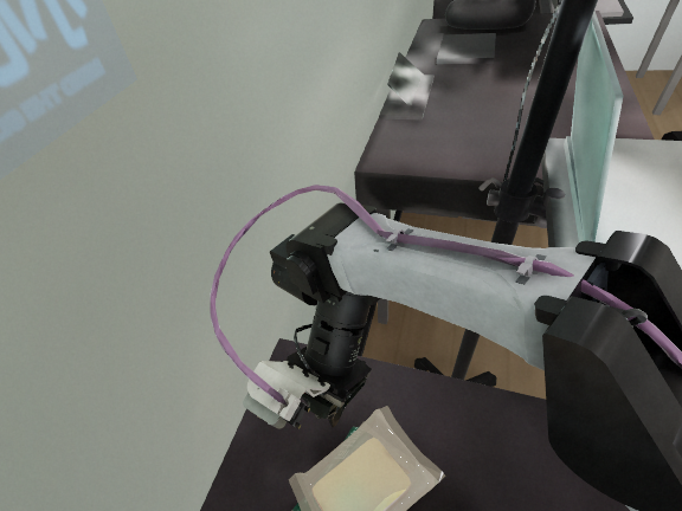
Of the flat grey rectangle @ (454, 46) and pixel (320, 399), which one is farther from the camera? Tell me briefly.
Probably the flat grey rectangle @ (454, 46).
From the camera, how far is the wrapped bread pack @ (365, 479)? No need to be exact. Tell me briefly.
About 46 cm.
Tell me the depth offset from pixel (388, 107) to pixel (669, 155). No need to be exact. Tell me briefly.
Roughly -48 cm.
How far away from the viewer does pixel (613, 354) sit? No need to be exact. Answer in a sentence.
It's roughly 19 cm from the lens.
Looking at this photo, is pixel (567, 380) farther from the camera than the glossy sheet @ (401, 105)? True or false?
false
